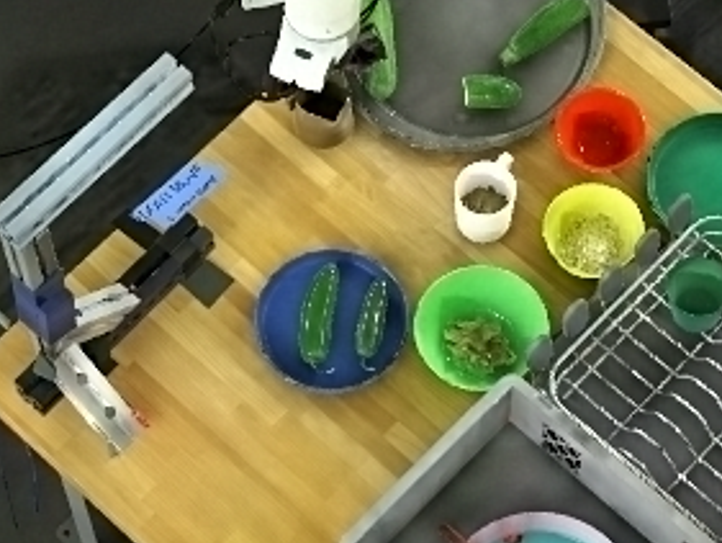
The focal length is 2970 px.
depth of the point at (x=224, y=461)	3.52 m.
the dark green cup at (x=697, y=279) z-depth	3.52 m.
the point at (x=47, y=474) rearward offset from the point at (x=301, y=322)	0.76 m.
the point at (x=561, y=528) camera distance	3.45 m.
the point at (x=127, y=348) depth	3.58 m.
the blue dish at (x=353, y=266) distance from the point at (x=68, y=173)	0.54 m.
